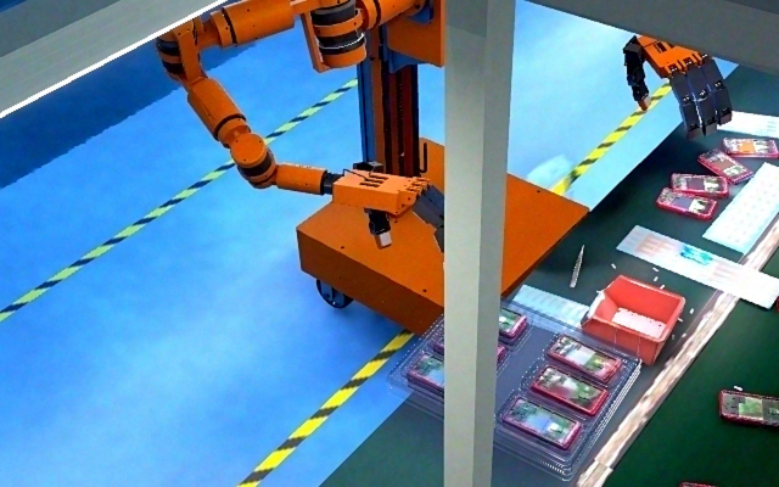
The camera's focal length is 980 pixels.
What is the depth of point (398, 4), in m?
2.080
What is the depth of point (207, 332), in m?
2.904
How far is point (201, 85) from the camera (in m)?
1.887
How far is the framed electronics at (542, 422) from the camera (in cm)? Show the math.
True size: about 12.4 cm
Edge pixels: (508, 407), (575, 438)
Apparent size = sqrt((575 - 508)^2 + (438 - 407)^2) = 74 px
Depth = focal length * true size / apparent size = 980 * 12.4 / 74 = 164.2 cm
